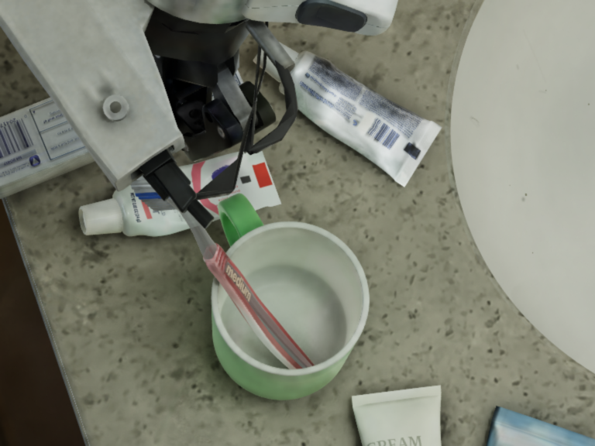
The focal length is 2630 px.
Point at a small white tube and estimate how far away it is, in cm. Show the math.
Location: (388, 126)
Endpoints: (339, 140), (371, 89)
Span in pixels = √((371 − 339)² + (140 − 89)²) = 60 px
Actual span ≈ 3.2 cm
Depth = focal length × actual span / span in pixels = 2630 × 3.2 / 60 = 140.3 cm
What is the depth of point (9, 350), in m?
2.19
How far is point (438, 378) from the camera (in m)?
1.35
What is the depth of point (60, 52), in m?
1.13
